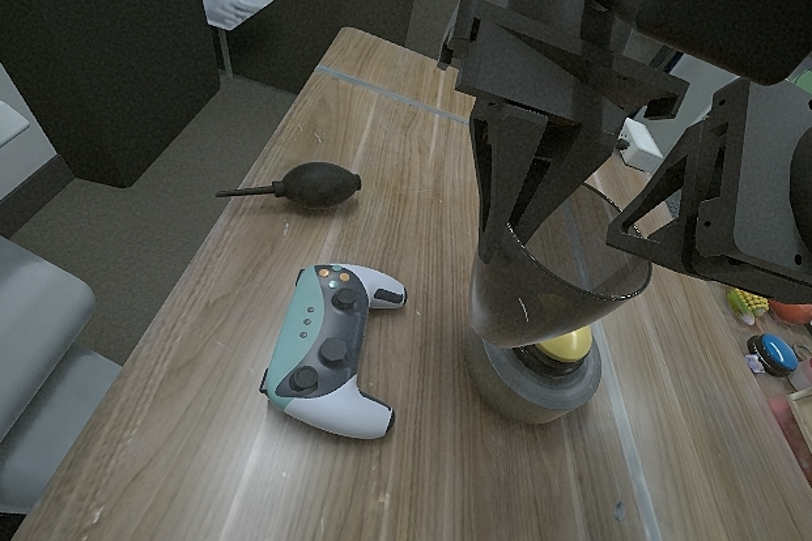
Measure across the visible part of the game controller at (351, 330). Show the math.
True size: about 14.8 cm
Edge pixels: (319, 428), (372, 269)
Size in pixels = sqrt((372 - 319)^2 + (428 - 269)^2) = 168 px
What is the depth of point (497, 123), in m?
0.141
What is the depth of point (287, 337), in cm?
28.0
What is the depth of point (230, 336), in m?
0.308
